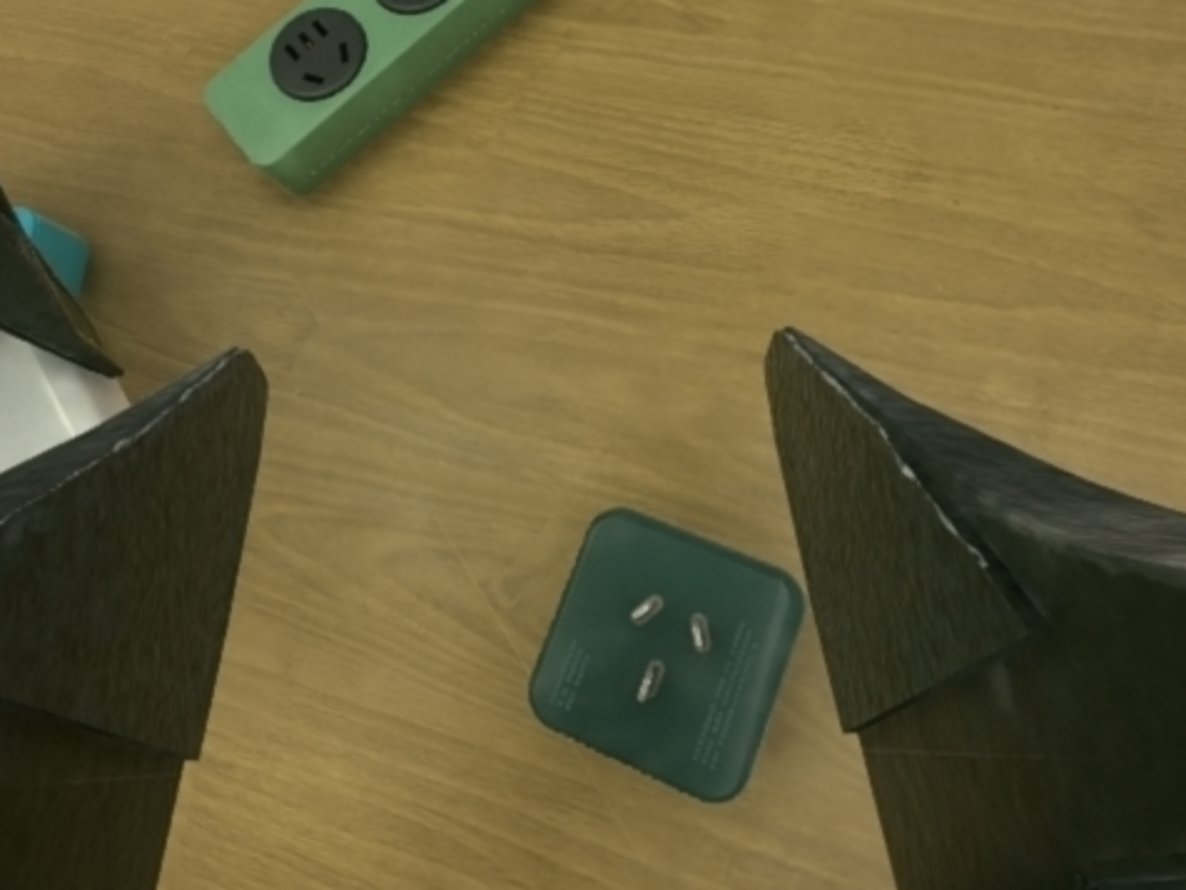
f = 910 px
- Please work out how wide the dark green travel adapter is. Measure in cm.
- 5.6 cm
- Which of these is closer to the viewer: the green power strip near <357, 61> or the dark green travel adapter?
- the dark green travel adapter
